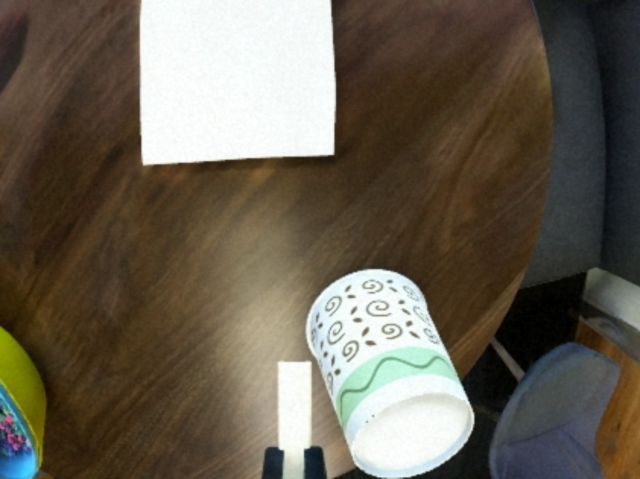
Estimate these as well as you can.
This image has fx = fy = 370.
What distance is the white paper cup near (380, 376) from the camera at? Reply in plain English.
Maybe 0.159 m.

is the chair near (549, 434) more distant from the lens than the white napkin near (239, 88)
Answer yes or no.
yes

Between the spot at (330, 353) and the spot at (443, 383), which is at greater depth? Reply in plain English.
The spot at (330, 353) is the more distant one.

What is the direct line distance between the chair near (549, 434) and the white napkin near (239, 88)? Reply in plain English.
It comes to 1.652 m.

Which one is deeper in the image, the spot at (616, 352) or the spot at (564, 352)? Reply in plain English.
Looks like the spot at (616, 352).

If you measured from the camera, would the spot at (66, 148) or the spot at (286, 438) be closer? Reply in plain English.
The spot at (286, 438) is closer.

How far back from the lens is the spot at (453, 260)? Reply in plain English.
Roughly 0.252 m.

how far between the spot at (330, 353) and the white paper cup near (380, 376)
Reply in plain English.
It's about 0.047 m.

